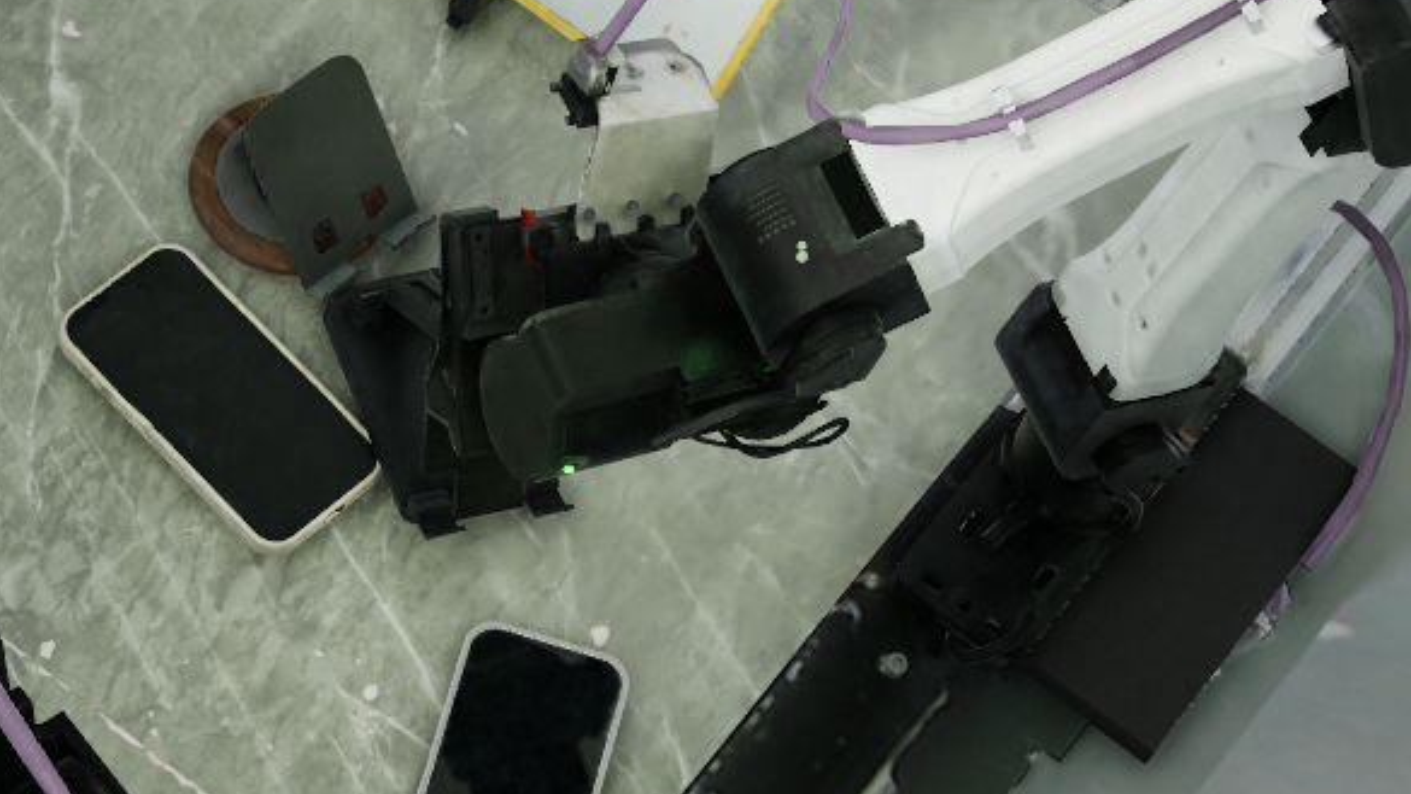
Operator: Longest visible extent of the phone located at (230,397)? Reply in plain English.
Robot: Best guess, 15 cm.
Operator: Do you know how wide the phone located at (230,397) is? Reply in plain English.
Robot: Around 8 cm across.
Operator: Does the width of the phone stand located at (278,203) exceed 4.4 cm?
Robot: Yep.
Operator: Between the black phone located at (524,732) and the phone located at (230,397), how far is it? Reply in plain English.
Robot: 21 cm or so.
